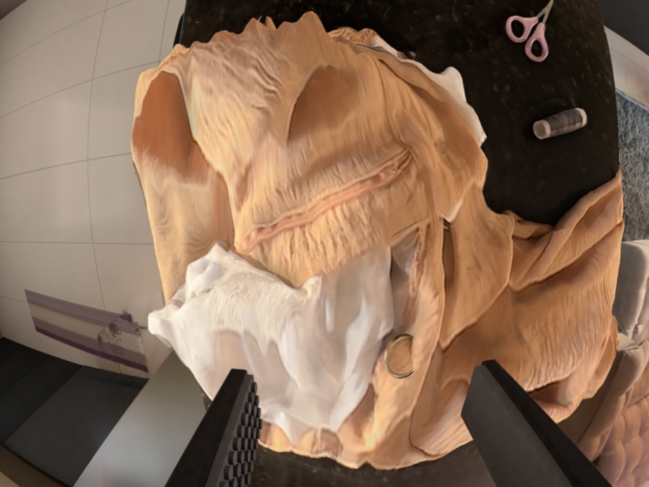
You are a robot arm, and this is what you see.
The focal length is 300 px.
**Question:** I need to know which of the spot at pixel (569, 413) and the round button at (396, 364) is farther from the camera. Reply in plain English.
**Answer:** The spot at pixel (569, 413) is further away.

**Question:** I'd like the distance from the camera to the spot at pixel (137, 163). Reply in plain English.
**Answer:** Its depth is about 164 mm.

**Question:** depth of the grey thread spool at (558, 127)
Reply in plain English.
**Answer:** 165 mm.

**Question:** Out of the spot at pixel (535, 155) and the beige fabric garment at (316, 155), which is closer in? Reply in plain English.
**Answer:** Should be the beige fabric garment at (316, 155).

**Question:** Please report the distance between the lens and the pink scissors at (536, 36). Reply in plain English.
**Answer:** Close to 158 mm.

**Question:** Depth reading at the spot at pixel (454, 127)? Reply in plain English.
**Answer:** That's 154 mm.

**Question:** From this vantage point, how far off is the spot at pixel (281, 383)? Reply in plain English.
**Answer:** It's roughly 159 mm from the lens.

